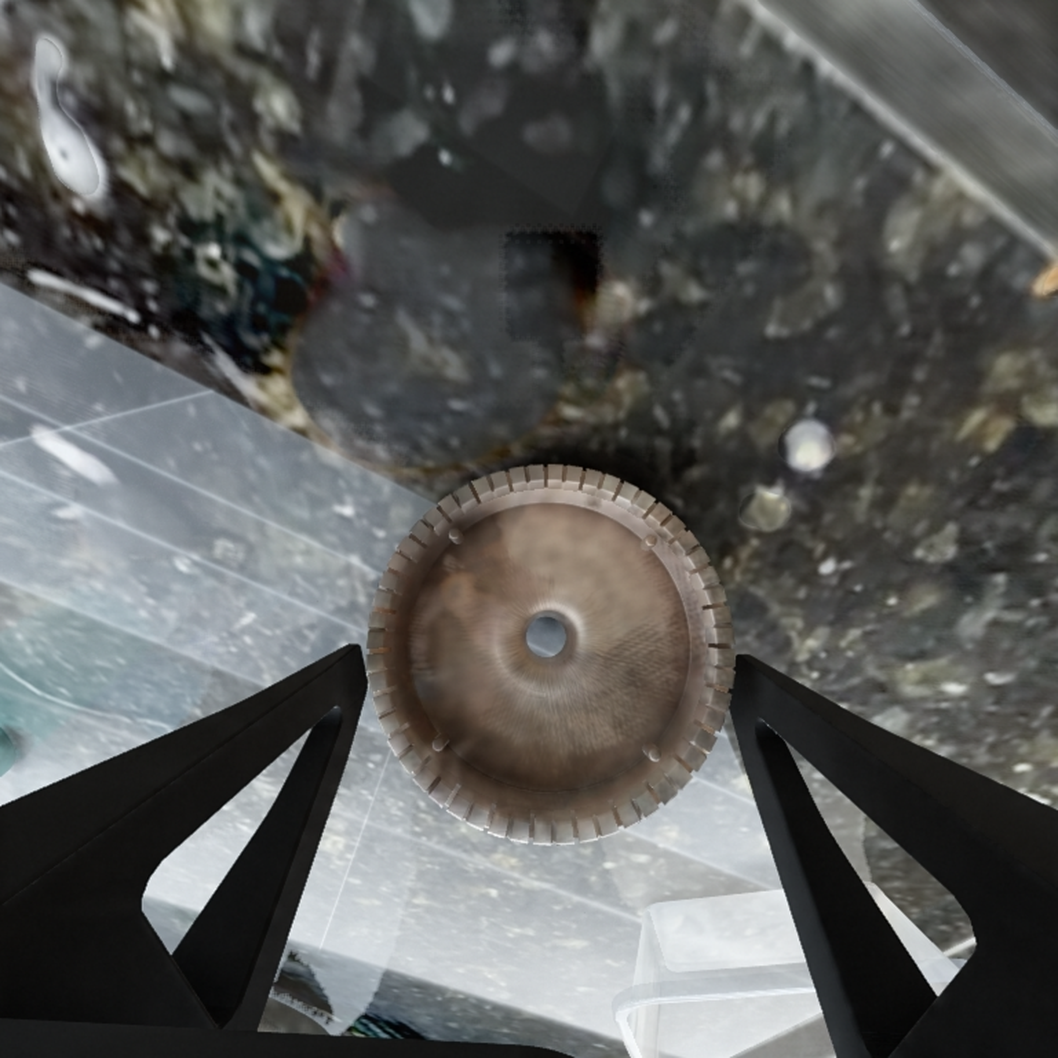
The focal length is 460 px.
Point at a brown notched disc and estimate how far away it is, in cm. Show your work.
Position in the image: (514, 748)
Endpoints: (551, 464), (551, 844)
Size in the image = 844 − 464 = 380 px
True size ≈ 7.9 cm
Distance = focal length × true size ÷ size in the image = 460 × 7.9 ÷ 380 = 9.6 cm
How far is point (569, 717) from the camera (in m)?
0.101
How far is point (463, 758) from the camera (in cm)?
10.1
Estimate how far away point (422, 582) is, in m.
0.109
